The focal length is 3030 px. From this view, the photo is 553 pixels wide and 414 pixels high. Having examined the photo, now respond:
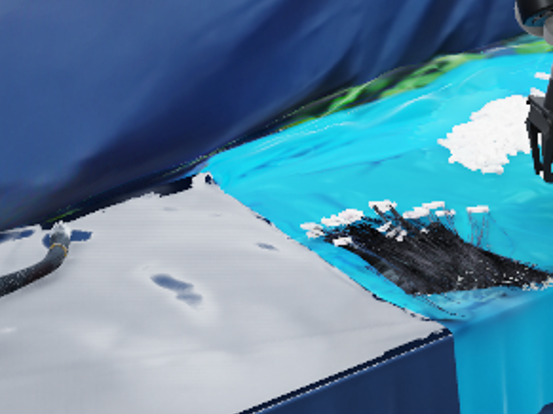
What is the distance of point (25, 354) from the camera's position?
3.84 m

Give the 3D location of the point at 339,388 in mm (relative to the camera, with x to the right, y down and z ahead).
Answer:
(77, 224, 3749)

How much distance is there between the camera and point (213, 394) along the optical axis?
3718 mm

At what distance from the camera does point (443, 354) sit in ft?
12.60

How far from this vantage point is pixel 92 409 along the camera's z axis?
12.131 feet

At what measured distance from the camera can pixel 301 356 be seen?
3.80m

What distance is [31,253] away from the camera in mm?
4092

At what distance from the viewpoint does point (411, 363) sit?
12.506 feet

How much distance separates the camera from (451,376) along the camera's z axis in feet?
12.66

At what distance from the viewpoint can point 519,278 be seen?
3.96 m

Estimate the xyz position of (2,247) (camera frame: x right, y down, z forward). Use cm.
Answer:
(-36.8, 5.5, 410.5)

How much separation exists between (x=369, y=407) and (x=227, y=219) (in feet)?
1.53

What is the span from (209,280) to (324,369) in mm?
299

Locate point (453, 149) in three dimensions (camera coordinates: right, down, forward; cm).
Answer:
(25.4, -8.3, 435.0)
